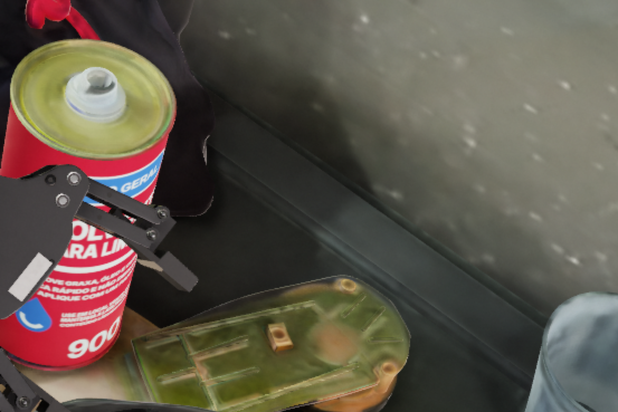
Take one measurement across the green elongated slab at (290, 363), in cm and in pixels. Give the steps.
True size ≈ 16.6 cm
Endpoints: (148, 394), (409, 338)
Size in the image = √((409 − 148)² + (394 − 338)²) = 267 px
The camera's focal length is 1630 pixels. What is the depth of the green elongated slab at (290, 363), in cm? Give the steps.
Depth = focal length × true size ÷ size in the image = 1630 × 16.6 ÷ 267 = 101.3 cm
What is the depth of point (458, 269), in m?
1.087
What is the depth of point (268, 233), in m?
1.079
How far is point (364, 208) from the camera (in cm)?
109.9
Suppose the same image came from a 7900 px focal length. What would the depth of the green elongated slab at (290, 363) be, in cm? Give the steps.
Depth = focal length × true size ÷ size in the image = 7900 × 16.6 ÷ 267 = 491.2 cm
